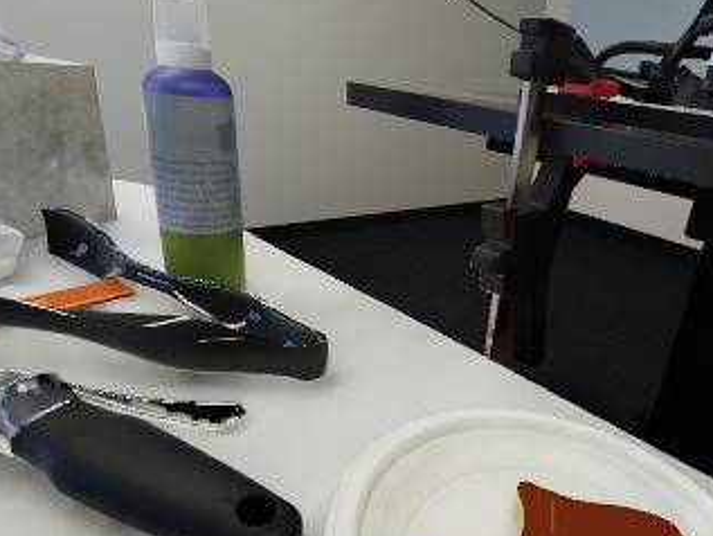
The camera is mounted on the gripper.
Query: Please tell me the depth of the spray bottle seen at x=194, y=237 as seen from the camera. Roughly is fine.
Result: roughly 38 cm
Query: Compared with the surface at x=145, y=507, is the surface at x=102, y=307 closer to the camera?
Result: no
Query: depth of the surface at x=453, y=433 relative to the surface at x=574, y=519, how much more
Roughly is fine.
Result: roughly 5 cm
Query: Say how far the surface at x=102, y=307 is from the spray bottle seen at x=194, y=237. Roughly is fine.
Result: roughly 7 cm
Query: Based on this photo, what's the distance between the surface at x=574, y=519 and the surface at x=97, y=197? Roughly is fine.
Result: roughly 49 cm
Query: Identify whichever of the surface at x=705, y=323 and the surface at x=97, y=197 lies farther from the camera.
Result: the surface at x=97, y=197
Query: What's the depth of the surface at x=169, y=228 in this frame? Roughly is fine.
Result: roughly 38 cm
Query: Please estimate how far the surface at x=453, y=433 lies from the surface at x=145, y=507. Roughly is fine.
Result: roughly 12 cm
